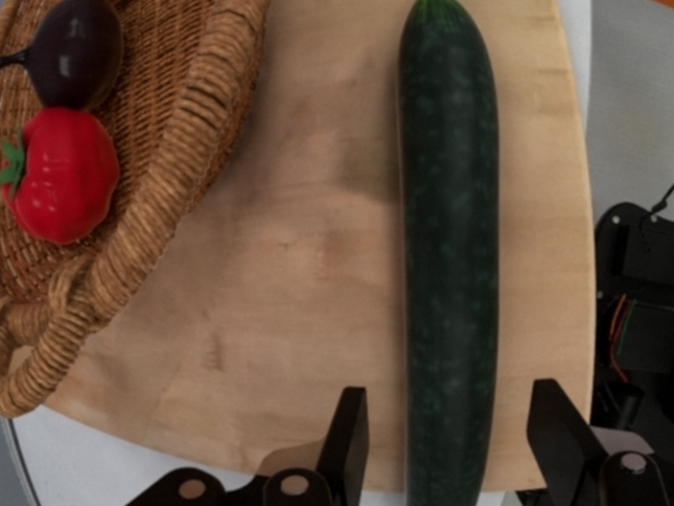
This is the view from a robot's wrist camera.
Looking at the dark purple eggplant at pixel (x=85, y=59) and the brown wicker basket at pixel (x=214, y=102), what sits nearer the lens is the brown wicker basket.
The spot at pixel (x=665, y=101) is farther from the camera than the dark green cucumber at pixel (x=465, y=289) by 0.38 m.
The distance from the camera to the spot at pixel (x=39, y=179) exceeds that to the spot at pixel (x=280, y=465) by 0.09 m.
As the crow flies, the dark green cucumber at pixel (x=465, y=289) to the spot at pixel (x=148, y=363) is 0.21 m.
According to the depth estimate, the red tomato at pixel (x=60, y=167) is 0.16 m from the camera.
